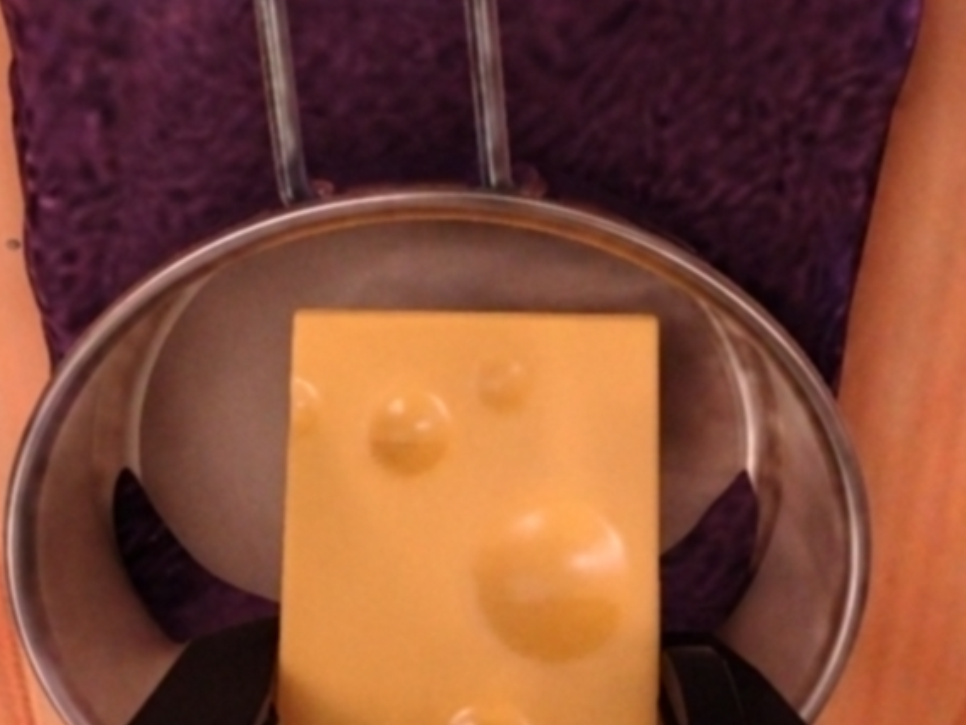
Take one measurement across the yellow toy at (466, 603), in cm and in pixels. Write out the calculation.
Real size ≈ 3.8 cm
Opposite edges: (281, 602), (658, 606)
Size in the image = sqrt((658 - 281)^2 + (606 - 602)^2) = 377 px
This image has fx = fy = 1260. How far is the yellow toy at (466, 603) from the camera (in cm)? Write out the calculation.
Depth = focal length * real size / size in the image = 1260 * 3.8 / 377 = 12.7 cm
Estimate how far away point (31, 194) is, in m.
0.15
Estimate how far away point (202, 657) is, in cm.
12.6
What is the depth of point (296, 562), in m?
0.13
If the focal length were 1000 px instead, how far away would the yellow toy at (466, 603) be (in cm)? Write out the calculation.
Depth = focal length * real size / size in the image = 1000 * 3.8 / 377 = 10.1 cm
